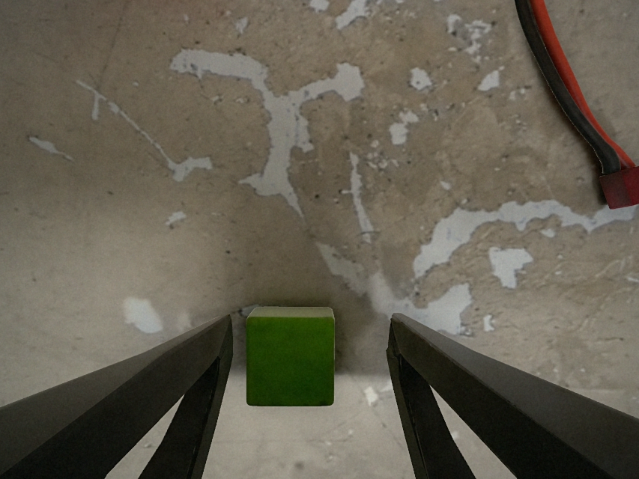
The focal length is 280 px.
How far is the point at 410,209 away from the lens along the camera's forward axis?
0.108m

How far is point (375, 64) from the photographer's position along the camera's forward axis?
0.349 feet

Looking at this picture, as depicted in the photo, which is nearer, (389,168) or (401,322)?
(401,322)

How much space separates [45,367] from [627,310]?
223 mm

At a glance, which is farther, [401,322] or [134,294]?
[134,294]

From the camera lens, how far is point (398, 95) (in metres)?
0.107

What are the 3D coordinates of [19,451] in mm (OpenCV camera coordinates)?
(-32, 23, 30)

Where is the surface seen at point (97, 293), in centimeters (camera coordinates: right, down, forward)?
(-8.5, 2.1, 10.6)

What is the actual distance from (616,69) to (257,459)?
7.92 inches

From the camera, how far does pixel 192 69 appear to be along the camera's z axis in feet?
0.345

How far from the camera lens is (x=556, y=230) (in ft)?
0.357

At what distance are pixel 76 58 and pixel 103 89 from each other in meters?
0.015

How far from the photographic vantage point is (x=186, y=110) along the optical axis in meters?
0.106

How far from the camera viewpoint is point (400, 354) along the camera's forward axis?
0.269ft

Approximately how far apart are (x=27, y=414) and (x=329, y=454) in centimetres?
10.3

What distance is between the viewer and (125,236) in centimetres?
10.6
